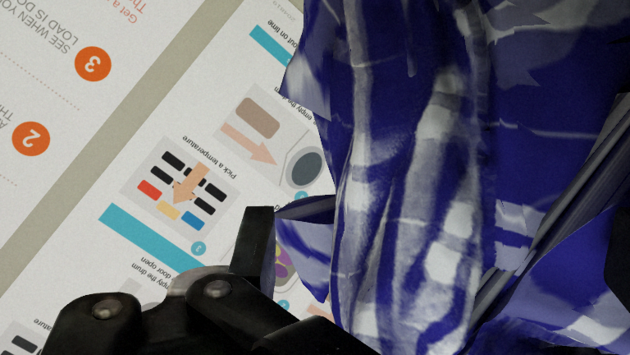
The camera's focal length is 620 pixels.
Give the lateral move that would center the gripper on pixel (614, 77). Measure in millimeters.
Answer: 56 mm right
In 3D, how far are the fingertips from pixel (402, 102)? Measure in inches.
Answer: 1.4 in
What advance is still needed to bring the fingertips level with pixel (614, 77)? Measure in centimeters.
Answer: 2.7 cm
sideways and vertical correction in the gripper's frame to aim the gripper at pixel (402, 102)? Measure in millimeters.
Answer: 7 mm left, 30 mm up
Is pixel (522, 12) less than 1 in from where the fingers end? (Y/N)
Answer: N
